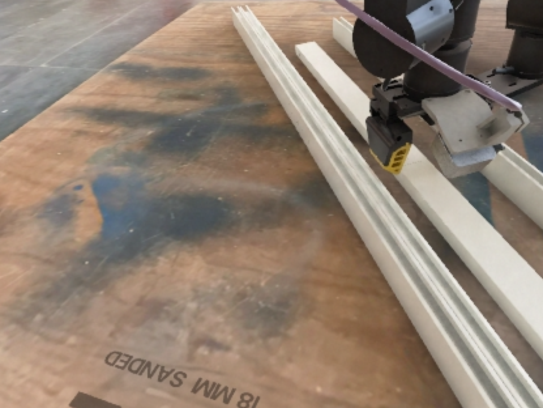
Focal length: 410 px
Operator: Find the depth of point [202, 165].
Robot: approx. 57.0 centimeters
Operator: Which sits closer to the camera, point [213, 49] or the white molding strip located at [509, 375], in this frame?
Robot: the white molding strip located at [509, 375]
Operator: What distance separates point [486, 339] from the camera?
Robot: approx. 30.7 centimeters
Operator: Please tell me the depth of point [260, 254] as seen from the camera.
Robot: approx. 43.5 centimeters
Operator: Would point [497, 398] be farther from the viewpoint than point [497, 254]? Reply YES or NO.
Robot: NO
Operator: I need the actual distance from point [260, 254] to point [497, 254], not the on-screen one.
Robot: approx. 23.0 centimeters
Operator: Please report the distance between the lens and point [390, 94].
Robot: approx. 41.8 centimeters
